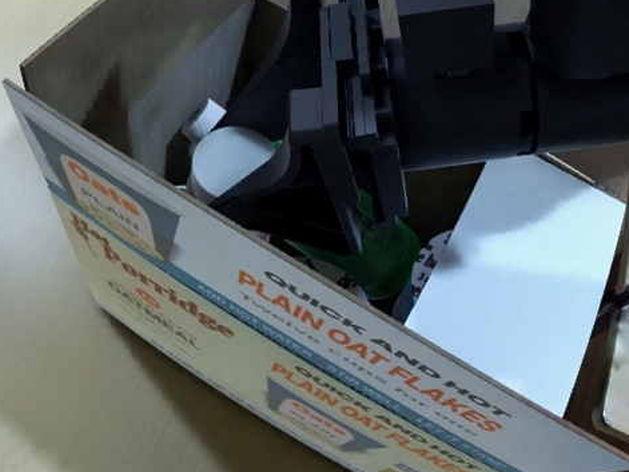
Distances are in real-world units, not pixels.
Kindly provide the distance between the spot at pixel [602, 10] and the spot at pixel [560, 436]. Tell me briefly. Close to 14.4cm.
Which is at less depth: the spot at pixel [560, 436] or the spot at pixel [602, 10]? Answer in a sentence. The spot at pixel [602, 10] is closer to the camera.
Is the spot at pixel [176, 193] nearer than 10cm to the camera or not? no
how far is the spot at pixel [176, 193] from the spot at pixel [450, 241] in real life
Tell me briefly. Around 18.3cm.
